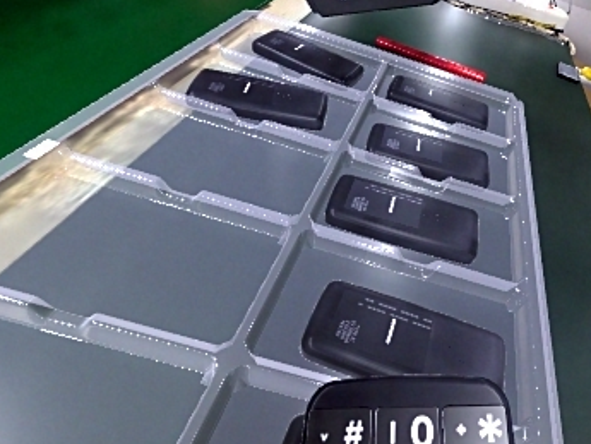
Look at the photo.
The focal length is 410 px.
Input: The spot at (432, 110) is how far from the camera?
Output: Approx. 38.1cm.
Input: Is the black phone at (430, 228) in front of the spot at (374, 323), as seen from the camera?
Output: No.
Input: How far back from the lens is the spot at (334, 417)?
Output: Approx. 9.6cm.
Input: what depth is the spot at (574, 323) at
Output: Approx. 24.1cm.
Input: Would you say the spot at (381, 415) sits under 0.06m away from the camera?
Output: No.
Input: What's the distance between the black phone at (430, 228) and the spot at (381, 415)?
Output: Approx. 19.7cm.
